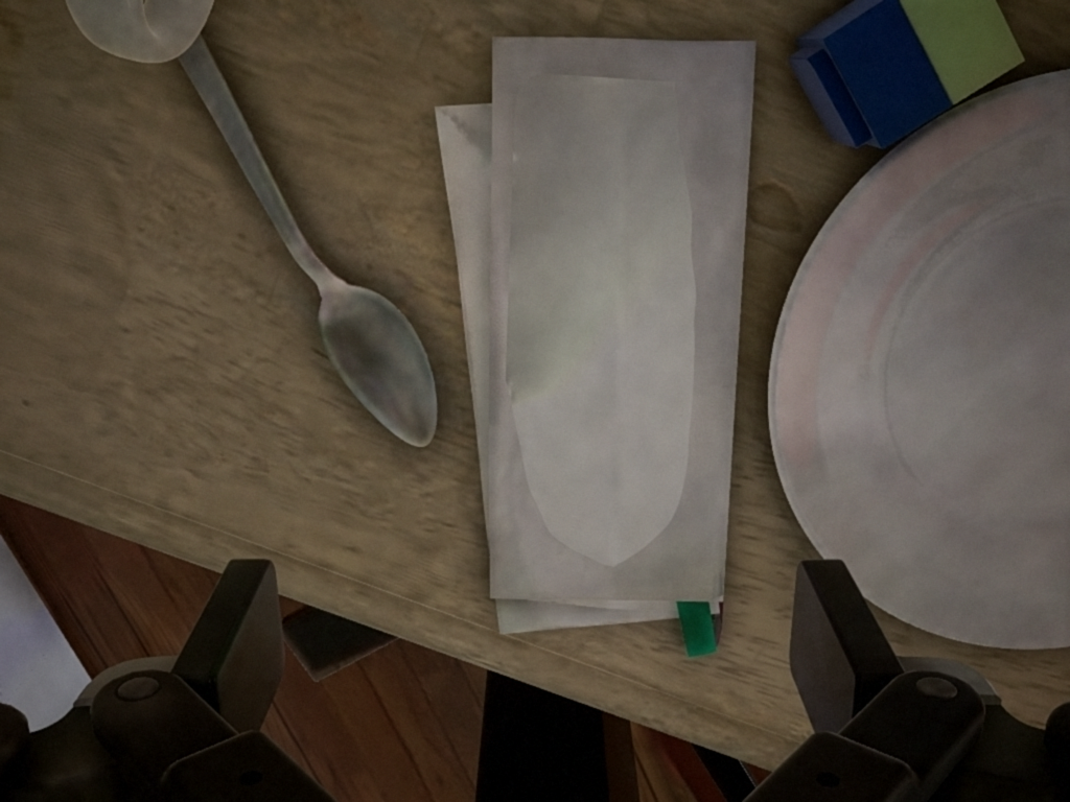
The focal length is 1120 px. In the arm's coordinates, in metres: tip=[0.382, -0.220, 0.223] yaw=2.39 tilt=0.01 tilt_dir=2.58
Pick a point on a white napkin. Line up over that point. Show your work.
White napkin: pixel (547, 191)
Going straight down, the gripper lands at: (533, 365)
Error right in the picture ≈ 0.003 m
Error up in the picture ≈ 0.051 m
Picture right, in the arm's axes = (cos(yaw), sin(yaw)) = (cos(2.39), sin(2.39)) = (-0.731, 0.683)
Picture up, in the arm's axes = (-sin(yaw), cos(yaw)) = (-0.683, -0.731)
Move = error right × picture right + error up × picture up = 0.003 × (-0.731, 0.683) + 0.051 × (-0.683, -0.731) = (-0.037, -0.035) m
Target = tip + move = (0.382, -0.220) + (-0.037, -0.035) = (0.345, -0.255) m
Distance to move = √((-0.037)² + (-0.035)²) = 0.051 m
Lined up before the move (within 0.02 m)? 0.051 ≥ 0.02, so no
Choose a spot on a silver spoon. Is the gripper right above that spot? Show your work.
Silver spoon: pixel (395, 358)
Going straight down, the gripper lands at: (533, 365)
Error right in the picture ≈ -0.041 m
Error up in the picture ≈ 0.001 m
Picture right, in the arm's axes = (cos(yaw), sin(yaw)) = (cos(2.39), sin(2.39)) = (-0.731, 0.683)
Picture up, in the arm's axes = (-sin(yaw), cos(yaw)) = (-0.683, -0.731)
Move = error right × picture right + error up × picture up = -0.041 × (-0.731, 0.683) + 0.001 × (-0.683, -0.731) = (0.029, -0.029) m
Target = tip + move = (0.382, -0.220) + (0.029, -0.029) = (0.411, -0.249) m
Distance to move = √(0.029² + (-0.029)²) = 0.041 m
Lined up (within 0.02 m)? 0.041 ≥ 0.02, so no
